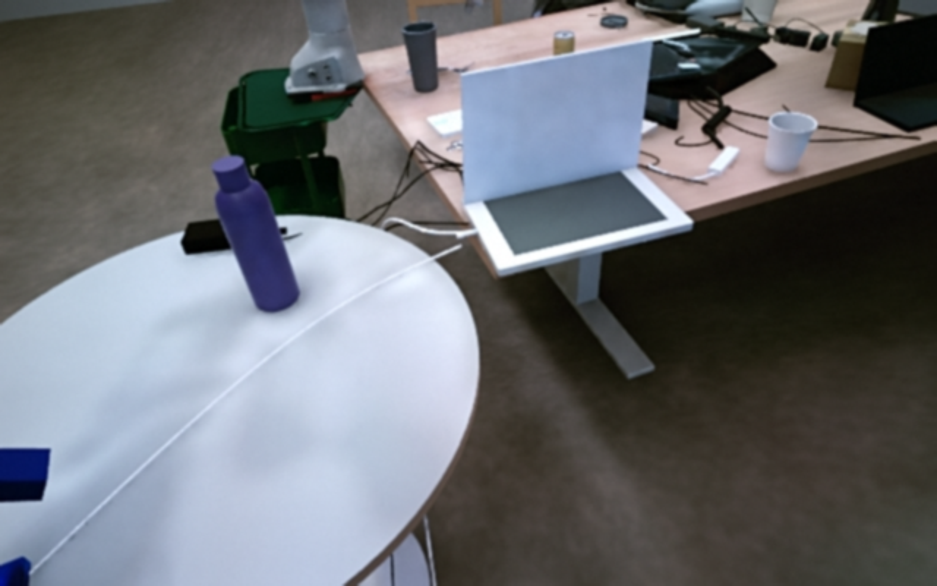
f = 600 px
Longest side of the white cup @ <785, 151> — how long?
=> 114 mm
Determine the physical width of the purple flask @ <251, 211>.
=> 74 mm
Which is further into the scene, the white keyboard @ <451, 126> or the white cup @ <785, 151>?
=> the white keyboard
How much length does the purple flask @ <251, 211> have?
=> 251 mm
Using depth, how far is the dark gray cup @ <425, 31> from the white keyboard @ <451, 126>?
=> 330 mm
